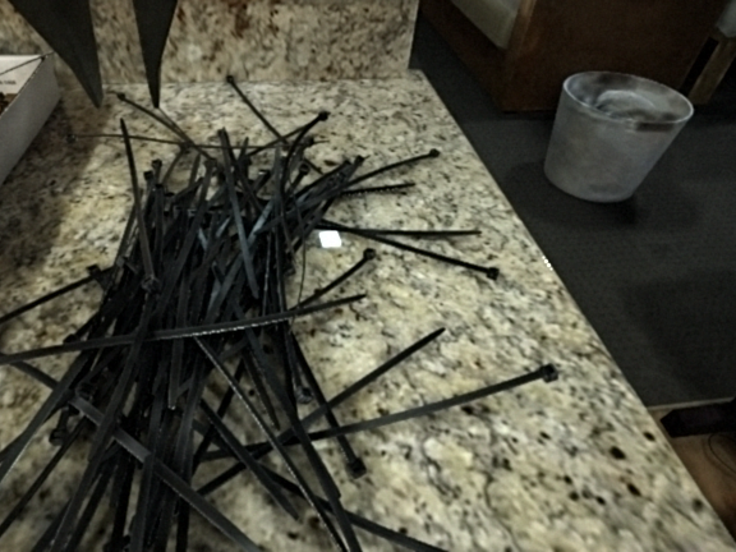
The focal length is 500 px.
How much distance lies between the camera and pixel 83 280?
0.926ft

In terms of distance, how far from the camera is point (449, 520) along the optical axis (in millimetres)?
221

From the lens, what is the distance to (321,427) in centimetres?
24.4

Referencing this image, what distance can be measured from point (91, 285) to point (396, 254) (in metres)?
0.19

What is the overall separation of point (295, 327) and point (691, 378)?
1.45 metres

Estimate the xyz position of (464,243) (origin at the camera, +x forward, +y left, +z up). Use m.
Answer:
(0.355, -0.066, 0.023)

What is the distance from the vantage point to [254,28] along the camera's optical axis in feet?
1.54

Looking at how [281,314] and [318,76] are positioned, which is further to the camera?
[318,76]

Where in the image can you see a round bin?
[620,150]

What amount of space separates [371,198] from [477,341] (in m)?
0.14

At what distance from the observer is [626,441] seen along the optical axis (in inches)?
10.22

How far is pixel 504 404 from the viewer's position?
0.873 ft

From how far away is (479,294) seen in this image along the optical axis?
0.32 metres

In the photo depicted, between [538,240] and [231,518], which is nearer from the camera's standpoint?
[231,518]

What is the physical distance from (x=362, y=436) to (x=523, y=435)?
80 millimetres

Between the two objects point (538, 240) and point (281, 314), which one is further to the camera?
point (538, 240)

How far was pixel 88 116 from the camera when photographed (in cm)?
42.6

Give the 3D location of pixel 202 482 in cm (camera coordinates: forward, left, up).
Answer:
(21.7, 7.4, -9.2)
